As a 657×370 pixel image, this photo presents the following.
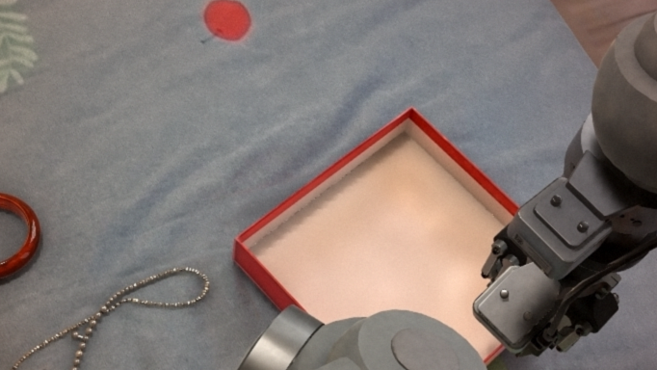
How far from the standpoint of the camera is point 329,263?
835 millimetres

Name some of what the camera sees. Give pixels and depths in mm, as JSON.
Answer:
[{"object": "silver beaded necklace", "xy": [158, 276], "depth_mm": 804}]

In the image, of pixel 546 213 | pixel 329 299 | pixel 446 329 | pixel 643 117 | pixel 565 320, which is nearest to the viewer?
pixel 446 329

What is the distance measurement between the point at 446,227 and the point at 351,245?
86 millimetres

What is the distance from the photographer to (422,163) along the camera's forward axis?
2.937ft

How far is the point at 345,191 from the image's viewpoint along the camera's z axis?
0.871m

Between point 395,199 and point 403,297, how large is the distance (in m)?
0.091

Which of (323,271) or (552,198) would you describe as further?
(323,271)

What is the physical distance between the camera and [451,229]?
0.865 meters

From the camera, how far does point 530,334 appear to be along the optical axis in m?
0.629

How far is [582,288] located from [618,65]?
114mm

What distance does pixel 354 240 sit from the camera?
849 millimetres

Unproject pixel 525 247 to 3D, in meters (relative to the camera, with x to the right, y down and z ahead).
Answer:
(0.109, 0.034, 0.555)

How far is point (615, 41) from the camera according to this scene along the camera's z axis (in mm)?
519

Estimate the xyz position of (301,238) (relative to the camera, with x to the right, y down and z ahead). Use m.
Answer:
(-0.023, 0.045, 0.843)

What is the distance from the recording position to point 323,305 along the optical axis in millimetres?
816

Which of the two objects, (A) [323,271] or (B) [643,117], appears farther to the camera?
(A) [323,271]

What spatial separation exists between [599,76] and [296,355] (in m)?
0.245
